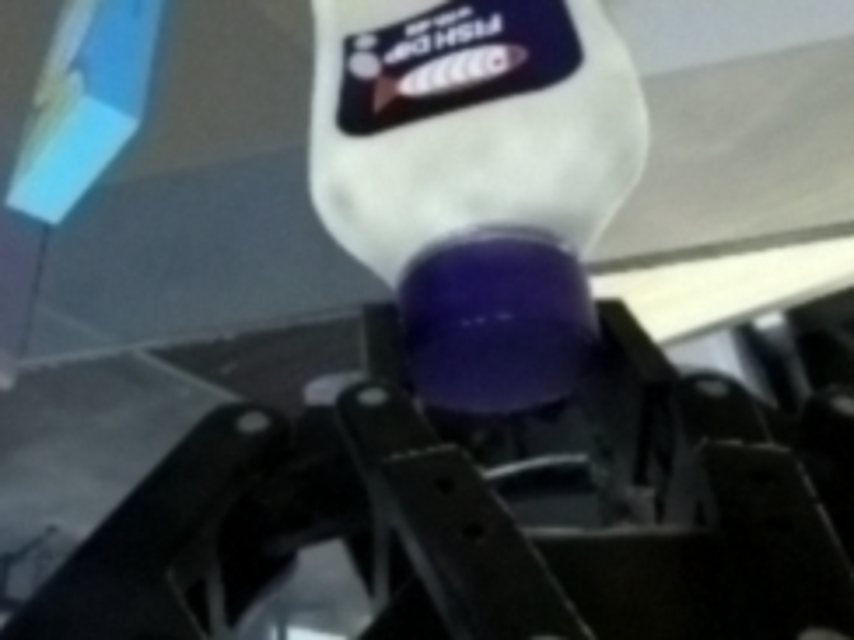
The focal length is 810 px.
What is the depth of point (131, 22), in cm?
27.8
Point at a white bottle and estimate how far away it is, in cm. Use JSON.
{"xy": [474, 33], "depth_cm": 17.9}
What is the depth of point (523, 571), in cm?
8.2
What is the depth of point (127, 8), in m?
0.280
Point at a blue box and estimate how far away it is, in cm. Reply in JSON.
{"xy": [106, 29], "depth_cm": 26.9}
